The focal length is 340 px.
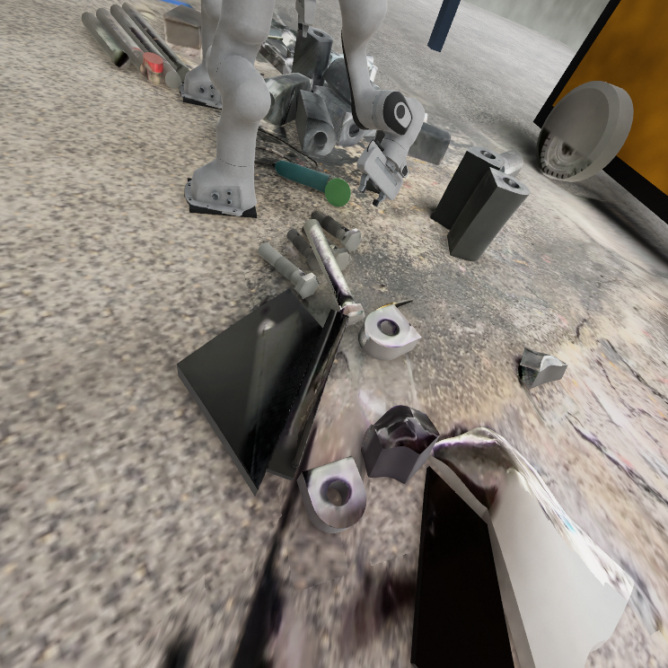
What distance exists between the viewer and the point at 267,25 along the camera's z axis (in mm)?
847

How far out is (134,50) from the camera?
5.178 feet

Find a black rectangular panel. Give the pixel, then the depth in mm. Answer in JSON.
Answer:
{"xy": [249, 399], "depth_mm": 698}

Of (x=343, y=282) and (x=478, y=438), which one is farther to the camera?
(x=343, y=282)

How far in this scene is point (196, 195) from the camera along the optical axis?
43.43 inches

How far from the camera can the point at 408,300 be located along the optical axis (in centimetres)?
110.0

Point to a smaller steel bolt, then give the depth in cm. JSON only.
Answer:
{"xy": [351, 240], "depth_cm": 113.5}

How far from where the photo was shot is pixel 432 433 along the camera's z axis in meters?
0.754

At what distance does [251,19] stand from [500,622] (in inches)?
53.92

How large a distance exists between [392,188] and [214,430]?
918mm

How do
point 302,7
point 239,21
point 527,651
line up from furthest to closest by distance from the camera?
point 302,7
point 239,21
point 527,651

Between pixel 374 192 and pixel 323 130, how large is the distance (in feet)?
1.099

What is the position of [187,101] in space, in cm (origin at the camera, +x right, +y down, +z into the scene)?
(-61.9, -98.4, 153.8)

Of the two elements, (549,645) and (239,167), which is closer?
(549,645)

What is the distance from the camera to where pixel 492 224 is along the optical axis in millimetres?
1233

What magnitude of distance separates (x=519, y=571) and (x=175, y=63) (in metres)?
2.217

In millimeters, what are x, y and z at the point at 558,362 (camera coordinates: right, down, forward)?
(698, 89, 1021)

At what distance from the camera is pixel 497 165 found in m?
1.254

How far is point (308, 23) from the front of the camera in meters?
1.423

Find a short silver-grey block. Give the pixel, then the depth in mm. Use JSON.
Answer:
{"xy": [347, 470], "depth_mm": 682}

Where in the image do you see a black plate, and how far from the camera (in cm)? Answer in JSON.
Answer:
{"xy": [460, 539], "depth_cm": 68.1}

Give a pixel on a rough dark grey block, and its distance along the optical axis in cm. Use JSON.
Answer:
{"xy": [397, 441], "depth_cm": 71.5}
